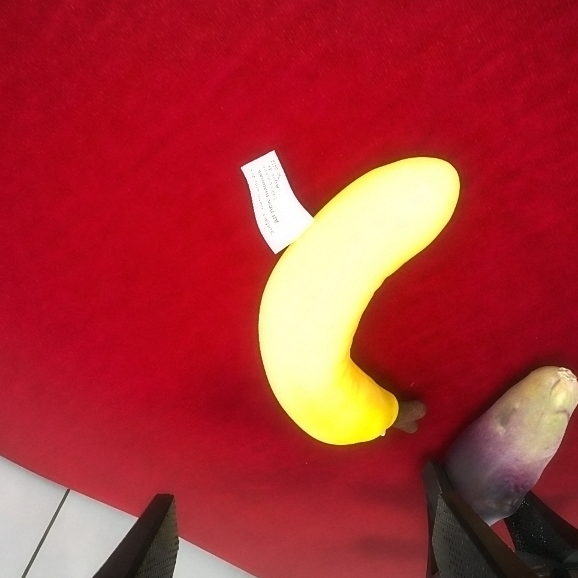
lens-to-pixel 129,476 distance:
14 in
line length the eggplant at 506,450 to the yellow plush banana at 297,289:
7 in
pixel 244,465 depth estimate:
13 in
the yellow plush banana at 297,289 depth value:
7 in
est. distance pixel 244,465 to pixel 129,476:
4 in
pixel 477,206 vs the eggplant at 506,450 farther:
the eggplant at 506,450
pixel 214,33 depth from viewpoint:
6 in
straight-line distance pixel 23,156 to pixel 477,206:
9 in
